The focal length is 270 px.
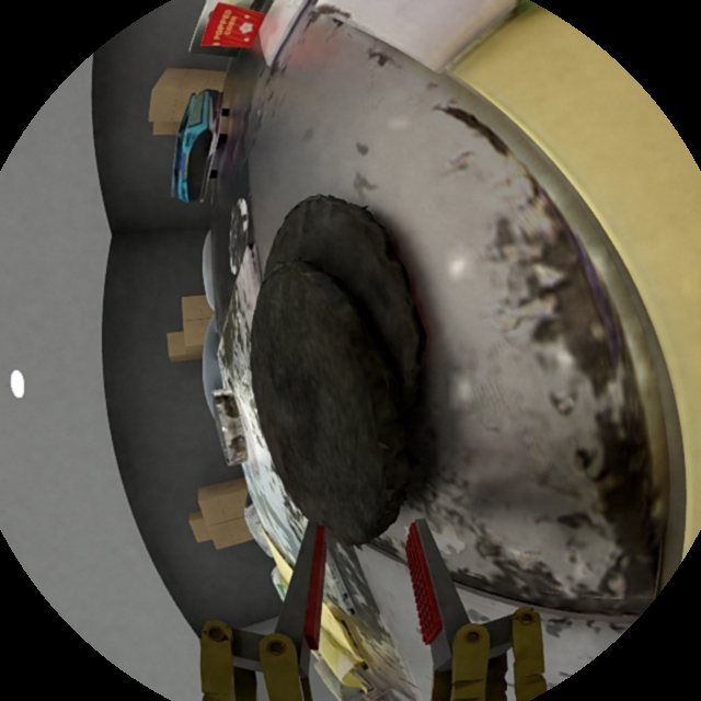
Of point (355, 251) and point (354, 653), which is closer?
point (355, 251)

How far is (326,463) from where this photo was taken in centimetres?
14.2

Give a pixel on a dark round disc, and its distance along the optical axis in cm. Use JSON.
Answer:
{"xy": [330, 356], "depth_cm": 12.4}

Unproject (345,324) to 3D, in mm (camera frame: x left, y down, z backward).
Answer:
(2, -11, -113)

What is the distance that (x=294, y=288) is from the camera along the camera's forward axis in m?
0.148

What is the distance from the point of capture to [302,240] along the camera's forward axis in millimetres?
172

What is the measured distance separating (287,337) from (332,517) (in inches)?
4.63

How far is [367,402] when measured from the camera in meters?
0.105

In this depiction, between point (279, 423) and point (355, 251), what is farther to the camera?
point (279, 423)

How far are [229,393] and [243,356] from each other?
0.645ft

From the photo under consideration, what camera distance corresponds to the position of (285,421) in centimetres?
19.2

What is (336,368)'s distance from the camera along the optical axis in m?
0.120

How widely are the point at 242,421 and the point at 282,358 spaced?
15.76 inches

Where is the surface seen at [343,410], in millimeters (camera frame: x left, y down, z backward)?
(3, 27, -119)

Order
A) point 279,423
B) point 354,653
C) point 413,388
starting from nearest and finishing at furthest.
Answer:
point 413,388
point 279,423
point 354,653

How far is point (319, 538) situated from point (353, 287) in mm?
119

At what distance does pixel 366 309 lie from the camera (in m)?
0.127

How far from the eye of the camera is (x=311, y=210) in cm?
15.9
